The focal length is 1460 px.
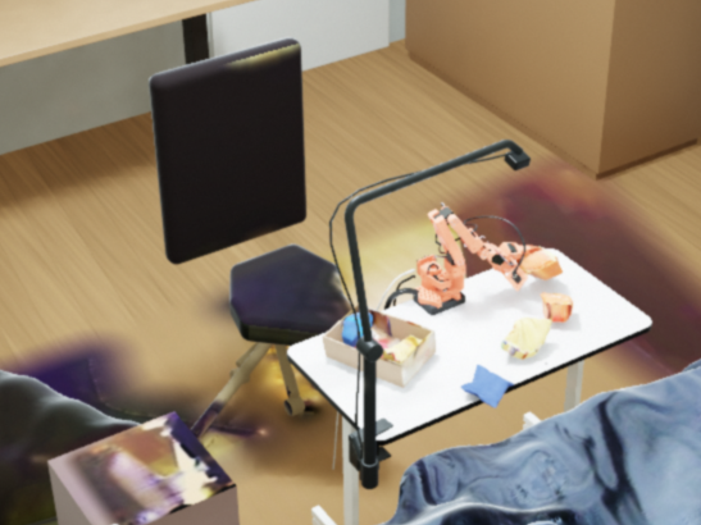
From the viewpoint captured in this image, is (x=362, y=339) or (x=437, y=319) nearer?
(x=362, y=339)

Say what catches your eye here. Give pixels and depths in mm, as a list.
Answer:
- blue bag (485,388): 3227 mm
- yellow bag (524,341): 3328 mm

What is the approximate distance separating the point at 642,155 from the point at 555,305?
1.902 m

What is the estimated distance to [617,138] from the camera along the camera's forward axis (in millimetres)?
5052

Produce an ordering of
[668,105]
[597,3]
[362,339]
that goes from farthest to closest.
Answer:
1. [668,105]
2. [597,3]
3. [362,339]

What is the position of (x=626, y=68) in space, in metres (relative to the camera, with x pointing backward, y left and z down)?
(-4.907, -0.923, -0.651)

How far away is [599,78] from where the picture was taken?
4918 millimetres

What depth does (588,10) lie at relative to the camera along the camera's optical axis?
4853 mm

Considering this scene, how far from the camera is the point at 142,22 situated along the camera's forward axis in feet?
14.816

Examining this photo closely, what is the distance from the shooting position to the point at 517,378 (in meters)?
3.291

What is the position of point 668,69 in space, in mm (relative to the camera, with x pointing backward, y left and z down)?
(-5026, -1091, -662)

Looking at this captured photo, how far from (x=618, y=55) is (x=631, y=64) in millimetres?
80

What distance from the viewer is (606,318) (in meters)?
3.477

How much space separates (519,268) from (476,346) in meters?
0.226

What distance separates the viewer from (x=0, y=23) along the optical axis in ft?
14.805

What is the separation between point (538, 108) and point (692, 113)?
1.784 ft

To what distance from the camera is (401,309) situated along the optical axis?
3.516 metres

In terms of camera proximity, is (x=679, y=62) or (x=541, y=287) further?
(x=679, y=62)
